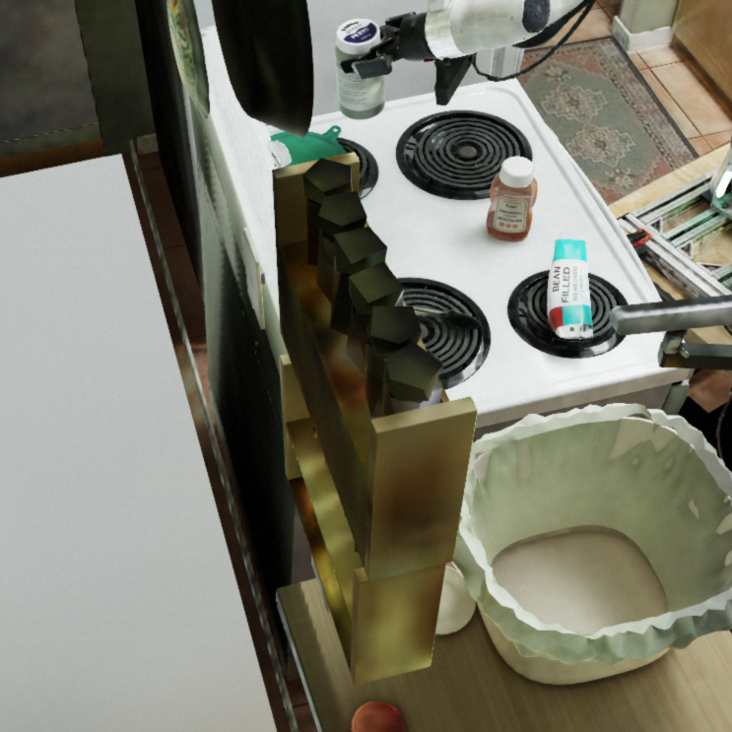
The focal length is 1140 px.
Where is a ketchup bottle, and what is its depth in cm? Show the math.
Pixel: (511, 214)
Opposite edges: (490, 205), (531, 210)
Size in the image = √((531 - 490)² + (210 - 205)²) = 41 px
Real size ≈ 6.8 cm
Depth = focal length × real size / size in the image = 1140 × 6.8 / 41 = 189.1 cm
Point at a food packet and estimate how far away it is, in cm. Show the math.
Pixel: (562, 275)
Opposite edges: (547, 288), (588, 288)
Size in the image = 588 - 547 = 41 px
Real size ≈ 6.3 cm
Depth = focal length × real size / size in the image = 1140 × 6.3 / 41 = 175.2 cm
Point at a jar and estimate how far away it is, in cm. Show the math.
Pixel: (351, 86)
Opposite edges: (337, 82), (384, 79)
Size in the image = √((384 - 337)² + (82 - 79)²) = 47 px
Real size ≈ 8.1 cm
Depth = focal length × real size / size in the image = 1140 × 8.1 / 47 = 196.5 cm
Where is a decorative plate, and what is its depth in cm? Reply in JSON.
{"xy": [181, 36], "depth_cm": 151.4}
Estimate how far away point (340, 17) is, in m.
2.283
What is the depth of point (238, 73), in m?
1.108
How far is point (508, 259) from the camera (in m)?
1.923
